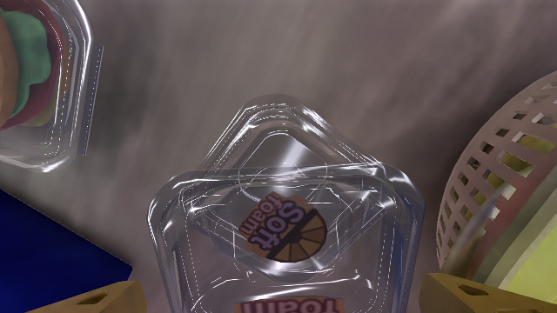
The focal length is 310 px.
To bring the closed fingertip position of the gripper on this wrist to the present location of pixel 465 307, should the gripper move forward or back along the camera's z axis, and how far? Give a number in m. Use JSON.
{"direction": "back", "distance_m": 0.021}

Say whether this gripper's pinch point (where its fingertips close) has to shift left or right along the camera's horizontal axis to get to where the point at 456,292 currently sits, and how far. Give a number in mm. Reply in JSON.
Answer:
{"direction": "right", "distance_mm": 45}

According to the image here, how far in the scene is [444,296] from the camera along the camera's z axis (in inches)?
3.17

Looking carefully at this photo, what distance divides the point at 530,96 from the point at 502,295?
8.8cm

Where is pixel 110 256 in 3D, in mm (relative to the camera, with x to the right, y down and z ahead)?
(-99, 59, 180)

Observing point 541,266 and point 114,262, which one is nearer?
point 541,266

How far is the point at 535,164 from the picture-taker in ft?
0.317

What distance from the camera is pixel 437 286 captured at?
84 millimetres

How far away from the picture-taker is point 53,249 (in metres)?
0.159

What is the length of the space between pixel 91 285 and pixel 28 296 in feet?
0.091

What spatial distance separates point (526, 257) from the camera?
0.288 feet

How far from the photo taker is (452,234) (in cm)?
13.2

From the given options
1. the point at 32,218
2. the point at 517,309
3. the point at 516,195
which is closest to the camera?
the point at 517,309

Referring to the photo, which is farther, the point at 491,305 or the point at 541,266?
the point at 541,266

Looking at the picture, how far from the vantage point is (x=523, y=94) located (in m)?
0.131

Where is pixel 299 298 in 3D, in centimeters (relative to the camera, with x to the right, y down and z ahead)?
(0.5, 3.2, 6.8)

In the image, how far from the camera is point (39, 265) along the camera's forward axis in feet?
0.490

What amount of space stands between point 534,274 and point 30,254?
0.231 metres

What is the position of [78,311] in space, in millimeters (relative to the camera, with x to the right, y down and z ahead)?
(-48, 37, 74)

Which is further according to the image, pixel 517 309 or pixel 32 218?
pixel 32 218

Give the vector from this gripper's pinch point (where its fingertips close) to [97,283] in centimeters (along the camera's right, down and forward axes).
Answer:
(-9.7, 2.7, 7.0)

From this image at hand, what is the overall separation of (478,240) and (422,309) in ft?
0.121

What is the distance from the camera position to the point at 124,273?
178 millimetres

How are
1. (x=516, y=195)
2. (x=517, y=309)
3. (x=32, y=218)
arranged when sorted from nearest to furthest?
1. (x=517, y=309)
2. (x=516, y=195)
3. (x=32, y=218)

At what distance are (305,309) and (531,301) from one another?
2.10 inches

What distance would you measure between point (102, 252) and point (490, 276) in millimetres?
189

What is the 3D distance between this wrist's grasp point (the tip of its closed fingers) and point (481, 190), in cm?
8.6
